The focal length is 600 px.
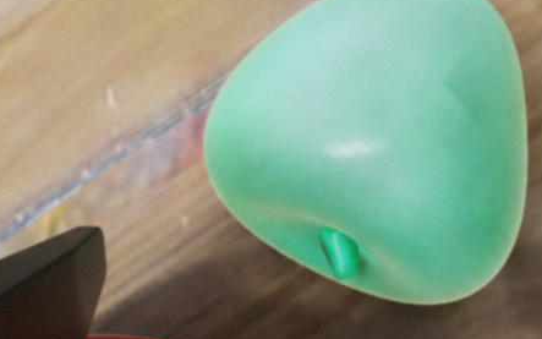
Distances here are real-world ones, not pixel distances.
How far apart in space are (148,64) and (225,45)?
0.093 feet

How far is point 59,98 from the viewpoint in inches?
8.49

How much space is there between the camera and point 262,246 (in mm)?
174

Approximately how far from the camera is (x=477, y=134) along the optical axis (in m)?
0.105

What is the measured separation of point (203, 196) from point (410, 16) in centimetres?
9.4

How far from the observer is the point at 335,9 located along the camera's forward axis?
4.68 inches

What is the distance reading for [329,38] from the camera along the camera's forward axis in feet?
0.364

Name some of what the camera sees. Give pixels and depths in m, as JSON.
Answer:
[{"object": "green apple", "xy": [340, 163], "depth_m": 0.102}]

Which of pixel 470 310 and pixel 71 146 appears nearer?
pixel 470 310

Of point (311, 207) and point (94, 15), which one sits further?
point (94, 15)

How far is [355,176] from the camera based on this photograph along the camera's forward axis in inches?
4.00

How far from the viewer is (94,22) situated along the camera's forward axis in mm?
222

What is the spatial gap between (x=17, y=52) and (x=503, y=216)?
190 mm

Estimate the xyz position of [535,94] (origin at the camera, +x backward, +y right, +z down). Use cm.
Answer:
(-16.3, 7.2, -2.0)

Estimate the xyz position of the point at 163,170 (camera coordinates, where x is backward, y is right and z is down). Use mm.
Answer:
(-193, -34, 0)

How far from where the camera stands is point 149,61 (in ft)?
0.683

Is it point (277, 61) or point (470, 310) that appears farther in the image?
point (470, 310)

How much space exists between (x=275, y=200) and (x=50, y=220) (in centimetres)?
11.2
